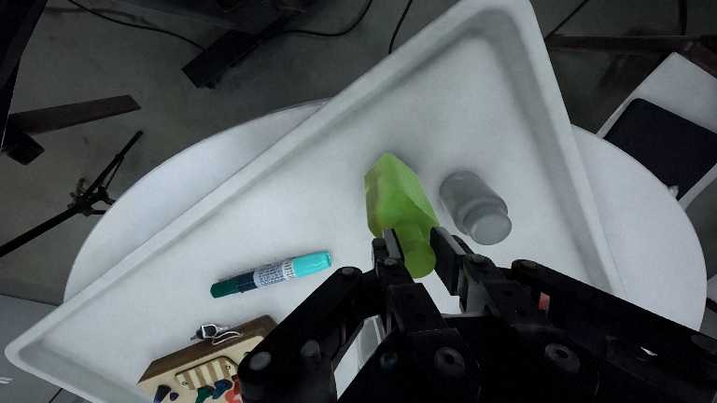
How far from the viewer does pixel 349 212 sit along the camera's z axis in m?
0.284

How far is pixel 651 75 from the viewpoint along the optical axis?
1.727 feet

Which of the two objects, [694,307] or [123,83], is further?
[123,83]

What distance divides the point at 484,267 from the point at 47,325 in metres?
0.457

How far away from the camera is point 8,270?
4.002 feet

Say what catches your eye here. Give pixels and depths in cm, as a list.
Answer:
- grey small bottle (470, 210): 22.2 cm

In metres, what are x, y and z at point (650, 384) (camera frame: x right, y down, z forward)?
(0.069, 0.043, 0.067)

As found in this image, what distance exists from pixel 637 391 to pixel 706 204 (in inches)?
50.91

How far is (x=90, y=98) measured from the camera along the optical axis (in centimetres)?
90.9

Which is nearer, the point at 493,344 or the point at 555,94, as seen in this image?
the point at 493,344

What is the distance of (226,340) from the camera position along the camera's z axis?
1.115ft

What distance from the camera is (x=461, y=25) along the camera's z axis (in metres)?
0.192

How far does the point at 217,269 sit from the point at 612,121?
75.2cm

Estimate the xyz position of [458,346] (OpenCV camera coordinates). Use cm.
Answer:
(2.4, 3.5, 6.7)

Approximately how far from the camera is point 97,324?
0.349m

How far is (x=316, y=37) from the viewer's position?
33.34 inches

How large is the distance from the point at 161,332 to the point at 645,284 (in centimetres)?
61.1

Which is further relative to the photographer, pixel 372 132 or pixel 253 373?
pixel 372 132
